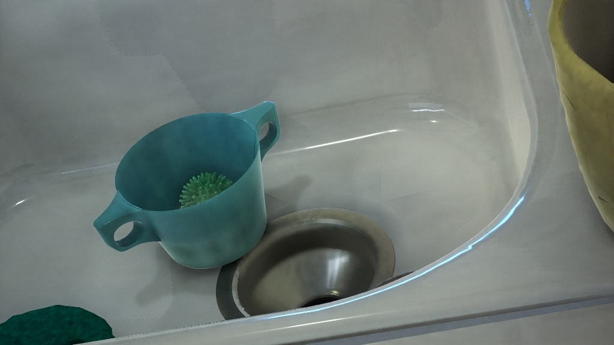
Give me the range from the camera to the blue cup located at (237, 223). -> Approx. 63.2 cm.
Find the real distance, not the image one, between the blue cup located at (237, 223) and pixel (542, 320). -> Approx. 35.3 cm.
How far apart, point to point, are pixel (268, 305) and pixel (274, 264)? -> Approx. 2.9 cm.
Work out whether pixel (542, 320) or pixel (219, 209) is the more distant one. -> Pixel (219, 209).
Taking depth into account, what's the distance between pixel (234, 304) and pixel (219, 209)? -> Approx. 6.1 cm.
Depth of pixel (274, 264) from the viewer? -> Approx. 67.8 cm.
